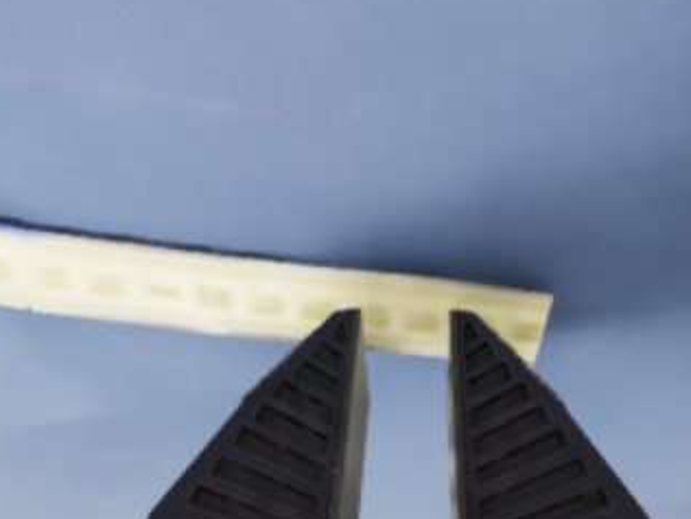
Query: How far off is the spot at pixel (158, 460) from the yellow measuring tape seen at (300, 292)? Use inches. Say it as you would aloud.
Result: three inches
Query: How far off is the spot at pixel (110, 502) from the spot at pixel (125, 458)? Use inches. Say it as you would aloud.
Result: one inch
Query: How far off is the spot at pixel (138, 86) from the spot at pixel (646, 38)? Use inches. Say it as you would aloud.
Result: three inches
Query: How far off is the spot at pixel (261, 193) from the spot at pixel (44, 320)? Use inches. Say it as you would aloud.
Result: two inches
